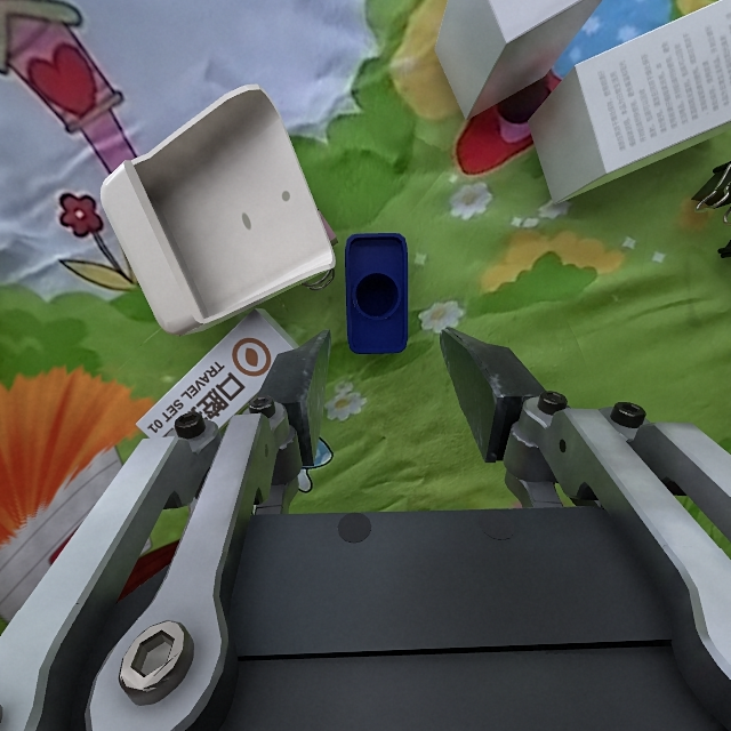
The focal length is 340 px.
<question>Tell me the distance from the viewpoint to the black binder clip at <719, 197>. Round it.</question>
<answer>6 inches.</answer>
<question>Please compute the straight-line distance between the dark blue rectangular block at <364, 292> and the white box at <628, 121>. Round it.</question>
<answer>4 inches.</answer>
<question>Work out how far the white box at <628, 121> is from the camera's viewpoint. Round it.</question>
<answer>5 inches.</answer>
